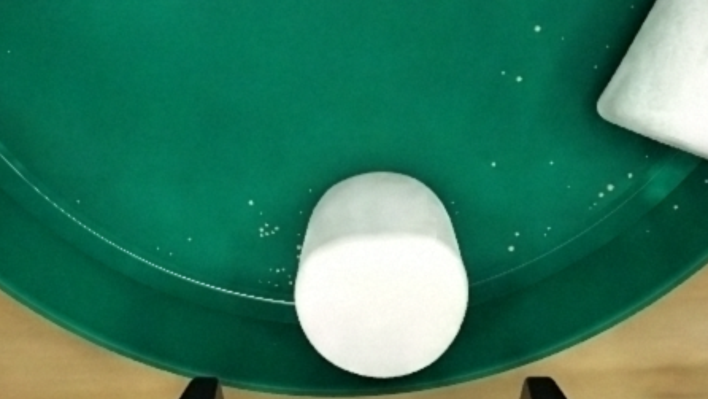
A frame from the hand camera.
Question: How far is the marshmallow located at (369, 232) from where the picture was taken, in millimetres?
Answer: about 133 millimetres

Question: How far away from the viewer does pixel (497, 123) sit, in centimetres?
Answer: about 15.4 centimetres

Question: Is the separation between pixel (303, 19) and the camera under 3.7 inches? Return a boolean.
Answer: false

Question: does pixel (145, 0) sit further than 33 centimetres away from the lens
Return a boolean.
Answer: false

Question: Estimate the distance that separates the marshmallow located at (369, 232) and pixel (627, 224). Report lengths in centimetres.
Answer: about 5.7 centimetres

